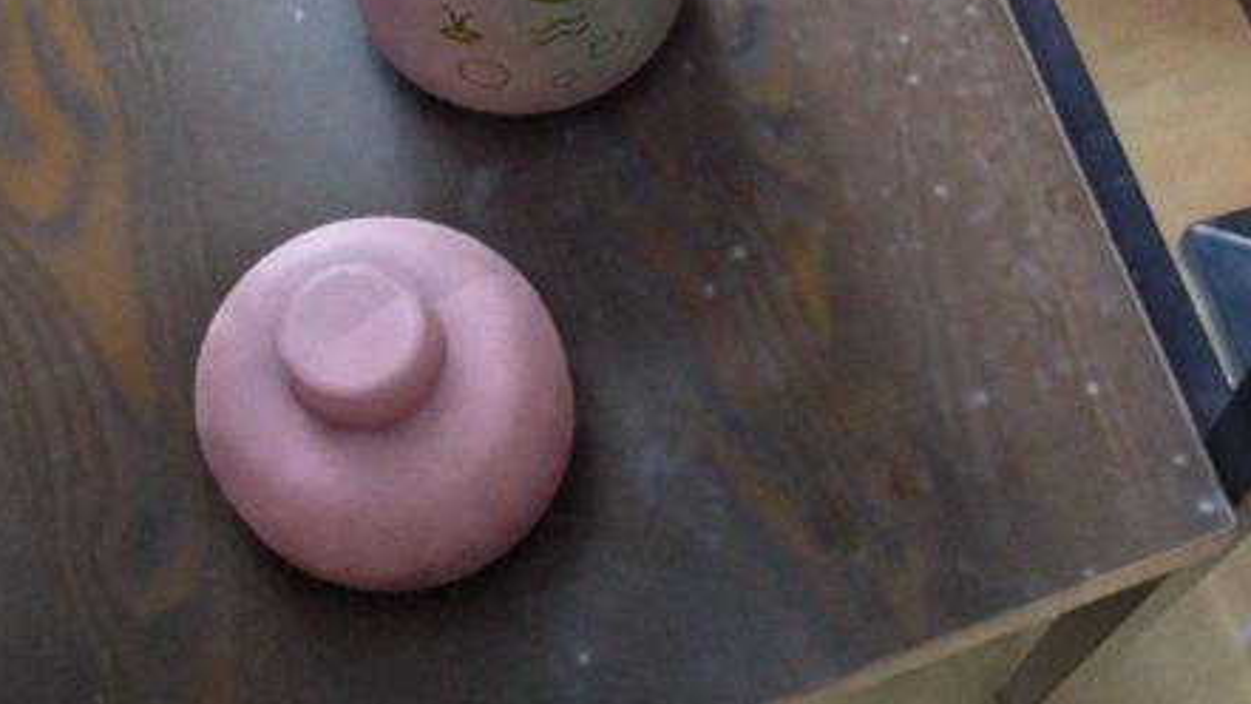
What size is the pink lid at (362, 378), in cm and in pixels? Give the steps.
True size ≈ 10.7 cm
Opposite edges: (252, 268), (521, 537)
Apparent size = √((521 - 252)² + (537 - 268)²) = 380 px
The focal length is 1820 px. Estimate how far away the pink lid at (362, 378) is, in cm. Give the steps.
Distance from the camera = focal length · true size / apparent size = 1820 · 10.7 / 380 = 51.2 cm
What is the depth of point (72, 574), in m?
0.543
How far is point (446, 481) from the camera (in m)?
0.502
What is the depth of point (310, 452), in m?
0.498
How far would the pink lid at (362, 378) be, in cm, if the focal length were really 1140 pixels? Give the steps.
Distance from the camera = focal length · true size / apparent size = 1140 · 10.7 / 380 = 32.1 cm
